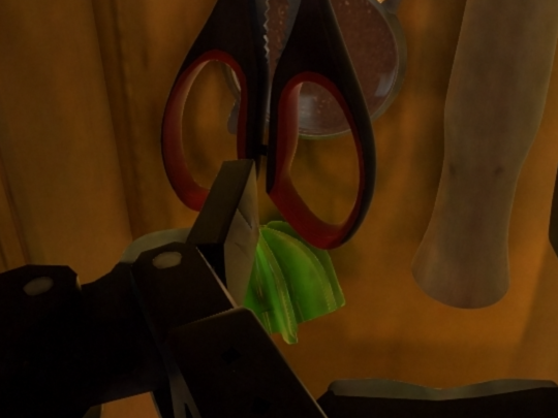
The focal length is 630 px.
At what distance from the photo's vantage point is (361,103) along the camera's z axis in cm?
22.5

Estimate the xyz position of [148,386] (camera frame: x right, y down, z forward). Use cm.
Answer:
(-2.0, 2.8, 11.0)

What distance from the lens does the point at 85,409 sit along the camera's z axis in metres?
0.11

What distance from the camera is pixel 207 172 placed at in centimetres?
30.2

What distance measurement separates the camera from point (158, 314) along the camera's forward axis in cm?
9.3

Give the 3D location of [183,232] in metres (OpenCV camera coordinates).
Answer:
(-0.018, 0.004, 0.125)

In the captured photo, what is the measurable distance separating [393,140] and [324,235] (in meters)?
0.06

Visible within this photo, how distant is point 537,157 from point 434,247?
6.5cm

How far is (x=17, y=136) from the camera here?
0.676 ft

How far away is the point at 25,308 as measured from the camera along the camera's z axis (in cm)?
9.9

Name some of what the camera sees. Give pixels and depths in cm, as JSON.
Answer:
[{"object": "wooden rolling pin", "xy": [474, 133], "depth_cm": 23.3}]

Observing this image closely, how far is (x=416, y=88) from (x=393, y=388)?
202 millimetres

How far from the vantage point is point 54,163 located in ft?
0.77

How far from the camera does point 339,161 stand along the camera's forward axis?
292mm
